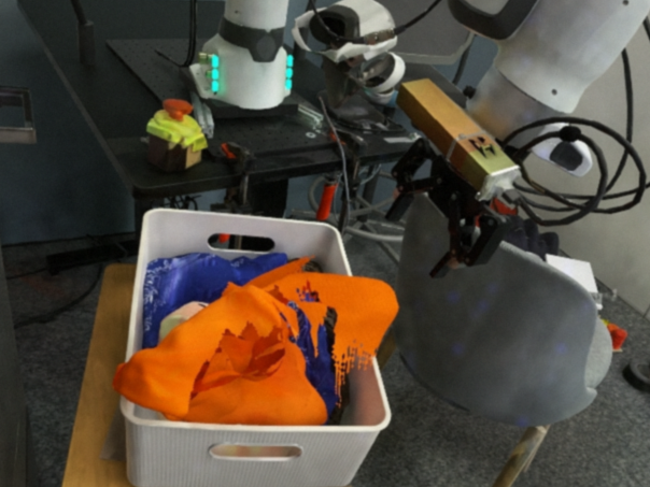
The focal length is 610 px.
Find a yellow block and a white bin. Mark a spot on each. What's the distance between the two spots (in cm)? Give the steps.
Yellow block: pixel (170, 134), depth ~ 95.2 cm
White bin: pixel (173, 466), depth ~ 66.8 cm
Difference in the image plane ~ 43.0 cm
Depth difference = 95.2 - 66.8 = 28.4 cm
Total distance = sqrt(difference in the image plane**2 + depth difference**2) = sqrt(43.0**2 + 28.4**2) = 51.5 cm
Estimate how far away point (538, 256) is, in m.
2.496
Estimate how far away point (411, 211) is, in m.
1.233
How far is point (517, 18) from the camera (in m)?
0.531
